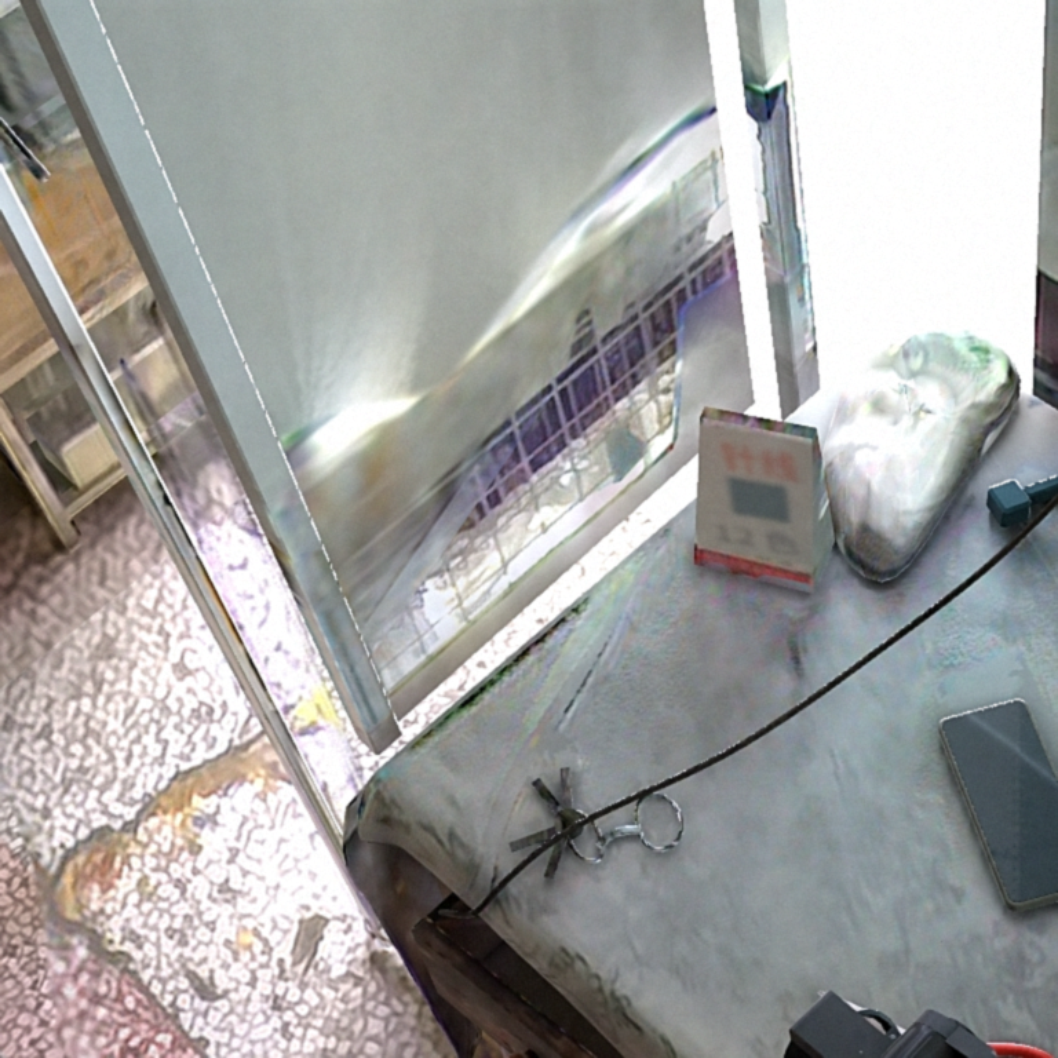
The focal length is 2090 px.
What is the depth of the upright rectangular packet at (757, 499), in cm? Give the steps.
True span ≈ 11.3 cm
Endpoints: (697, 497), (829, 502)
Span in the image = sqrt((829 - 697)^2 + (502 - 497)^2) = 132 px
Depth = focal length * true span / span in the image = 2090 * 11.3 / 132 = 178.9 cm
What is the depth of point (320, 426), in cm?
160.6
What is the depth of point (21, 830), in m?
2.853
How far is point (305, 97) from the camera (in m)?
1.410
